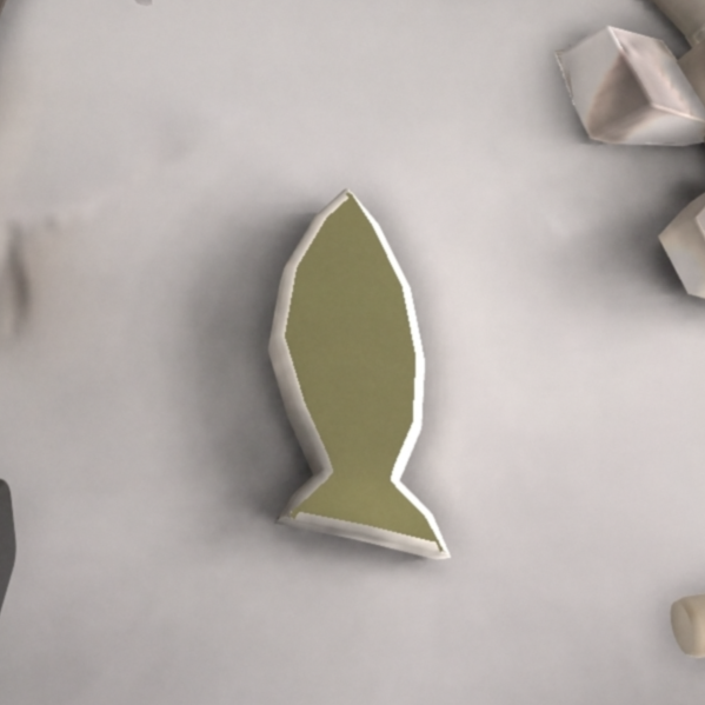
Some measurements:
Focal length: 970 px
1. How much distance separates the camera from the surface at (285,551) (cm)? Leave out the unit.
15.3
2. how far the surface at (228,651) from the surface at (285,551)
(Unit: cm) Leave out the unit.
1.8
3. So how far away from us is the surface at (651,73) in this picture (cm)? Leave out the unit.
16.8
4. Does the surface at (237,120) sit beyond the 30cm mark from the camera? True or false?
false
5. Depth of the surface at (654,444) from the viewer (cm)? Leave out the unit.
16.1
